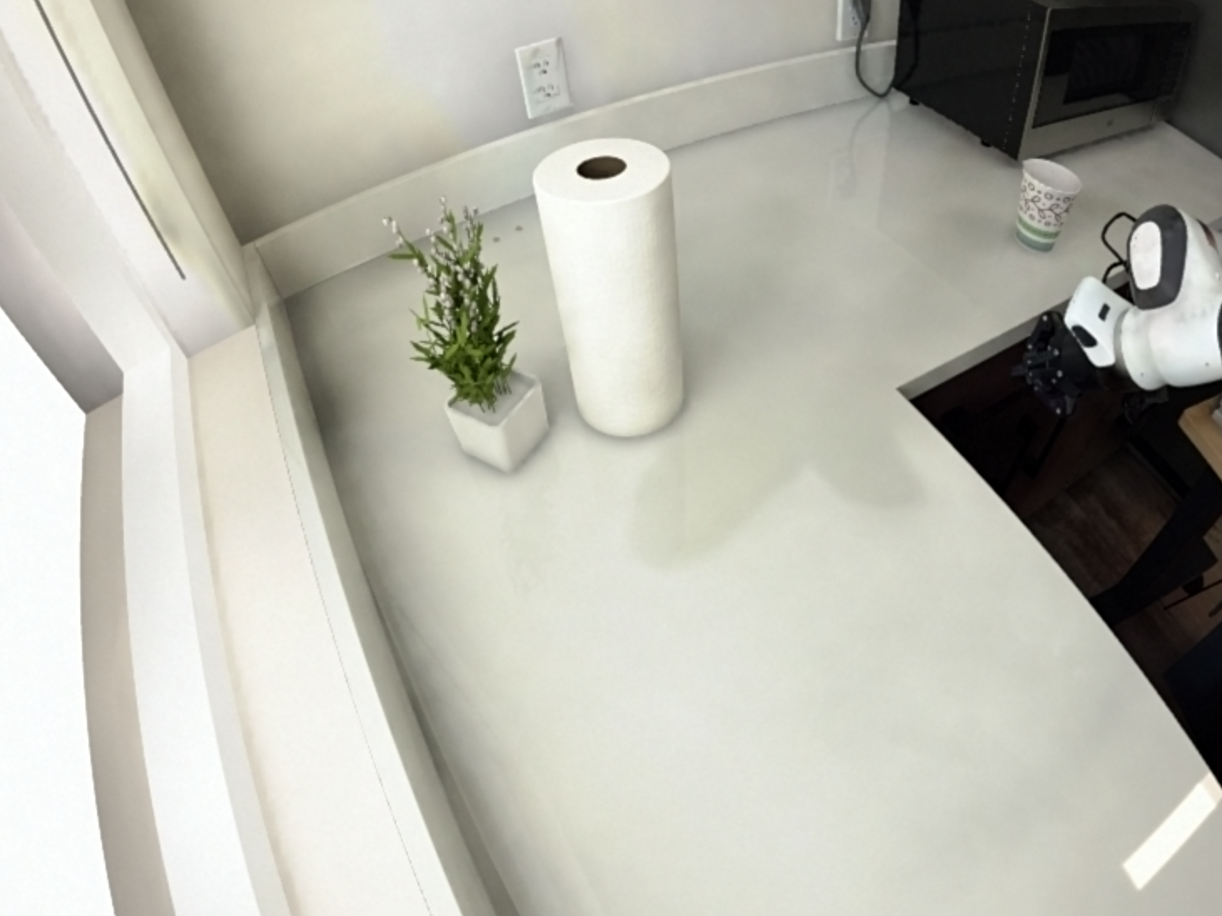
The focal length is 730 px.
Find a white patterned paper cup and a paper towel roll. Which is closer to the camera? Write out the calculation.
White patterned paper cup: pixel (1045, 203), depth: about 76.0 cm
Paper towel roll: pixel (632, 341), depth: about 63.9 cm
Depths: 63.9 < 76.0
Answer: paper towel roll
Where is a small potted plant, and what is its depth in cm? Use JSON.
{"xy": [483, 410], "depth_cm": 71.0}
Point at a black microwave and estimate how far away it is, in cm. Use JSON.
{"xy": [1027, 35], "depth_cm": 77.4}
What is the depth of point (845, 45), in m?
1.062
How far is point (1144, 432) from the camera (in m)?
1.503
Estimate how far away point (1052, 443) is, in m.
1.054
